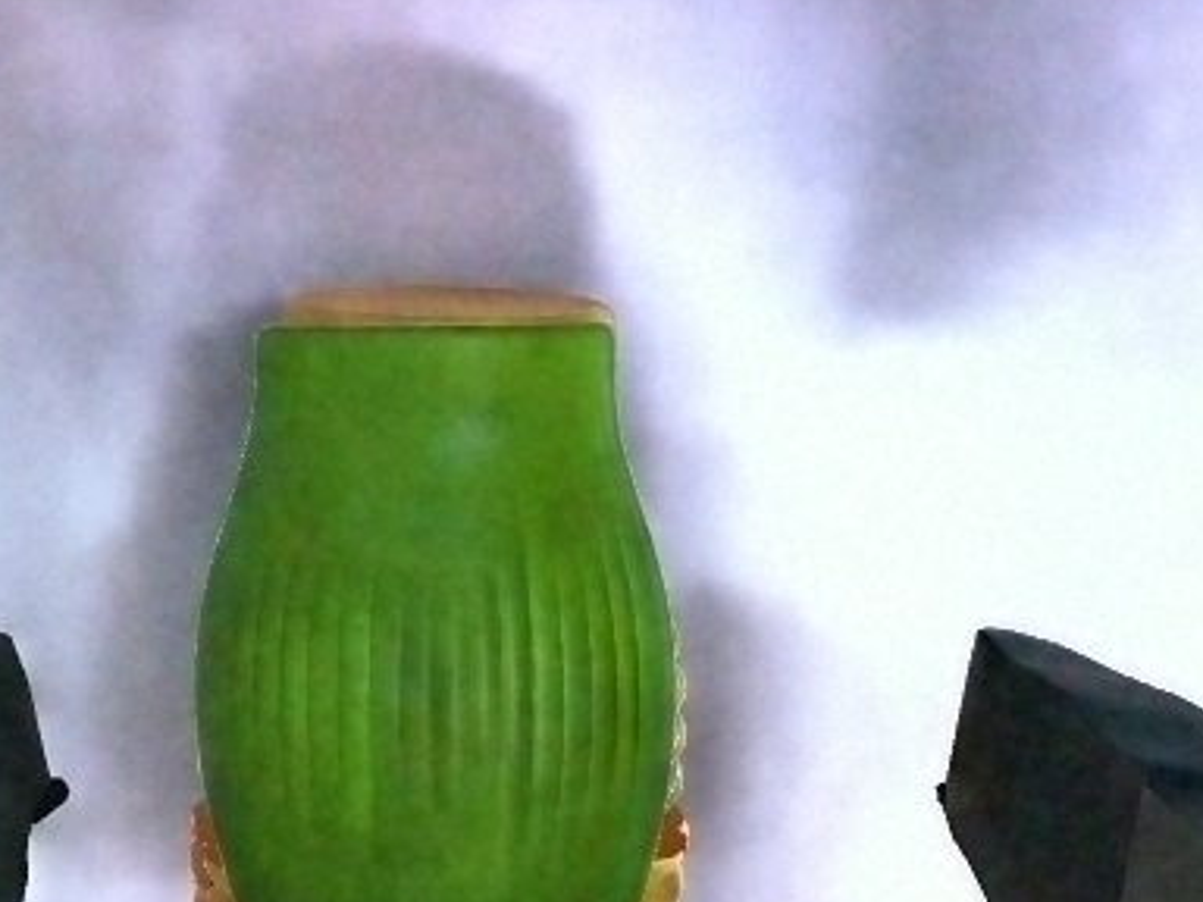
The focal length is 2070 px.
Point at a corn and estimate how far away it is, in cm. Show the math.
Pixel: (415, 515)
Endpoints: (194, 681), (675, 681)
Span in the image = 675 - 194 = 481 px
Actual span ≈ 3.5 cm
Distance = focal length × actual span / span in the image = 2070 × 3.5 / 481 = 15.1 cm
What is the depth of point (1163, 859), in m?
0.109
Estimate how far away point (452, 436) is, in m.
0.147
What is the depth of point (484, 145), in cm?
17.2
